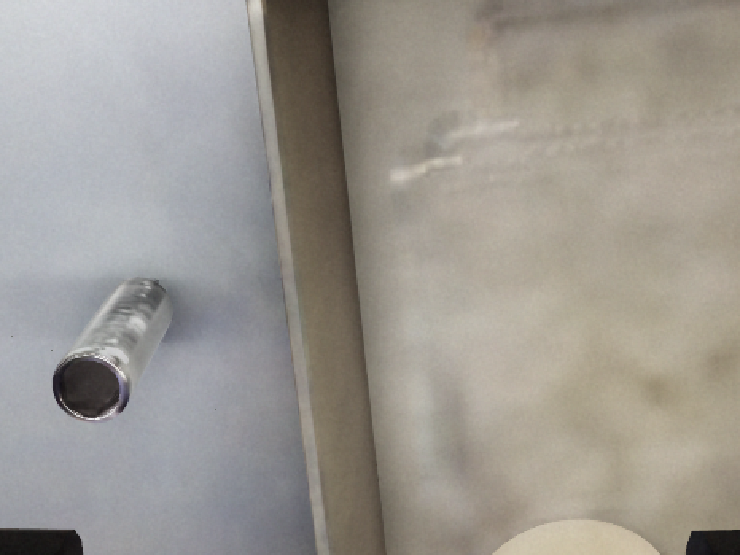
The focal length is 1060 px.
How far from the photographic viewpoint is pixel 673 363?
0.278m

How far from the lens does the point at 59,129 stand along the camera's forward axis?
26.2 centimetres

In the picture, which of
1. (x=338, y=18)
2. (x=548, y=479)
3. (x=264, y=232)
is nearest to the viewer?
(x=338, y=18)

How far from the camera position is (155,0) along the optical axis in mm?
250

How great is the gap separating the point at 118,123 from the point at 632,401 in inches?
5.97

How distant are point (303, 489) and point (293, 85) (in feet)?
0.405

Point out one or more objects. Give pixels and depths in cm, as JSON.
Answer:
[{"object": "single chrome socket", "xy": [140, 302], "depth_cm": 25.9}]

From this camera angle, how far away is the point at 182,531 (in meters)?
0.300

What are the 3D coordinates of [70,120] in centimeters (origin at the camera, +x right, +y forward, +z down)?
(-7.4, 26.1, -3.9)

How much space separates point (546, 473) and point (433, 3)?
0.130 metres

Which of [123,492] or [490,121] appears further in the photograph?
[123,492]

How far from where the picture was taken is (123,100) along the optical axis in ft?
0.850

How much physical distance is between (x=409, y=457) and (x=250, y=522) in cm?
4.9

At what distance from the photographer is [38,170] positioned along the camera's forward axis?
26.5cm

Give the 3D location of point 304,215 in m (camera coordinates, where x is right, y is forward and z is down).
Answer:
(-0.014, 0.228, -0.013)

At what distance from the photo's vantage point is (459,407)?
0.930 feet

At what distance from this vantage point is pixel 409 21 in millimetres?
249

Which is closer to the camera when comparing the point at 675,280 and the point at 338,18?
the point at 338,18
